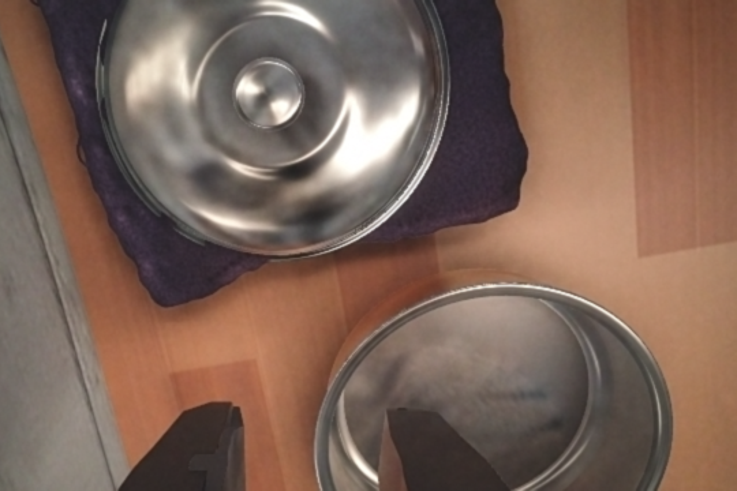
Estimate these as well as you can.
distance camera to the folded purple cloth at (461, 162)	16.3 cm
closest to claw, point (183, 172) or point (556, 60)	Point (183, 172)
remaining gripper advance to point (695, 452)	5.4 cm
fingertip-to-folded purple cloth at (461, 162) lateral offset	Right 4.1 cm
lateral correction for point (695, 452)	Right 12.6 cm
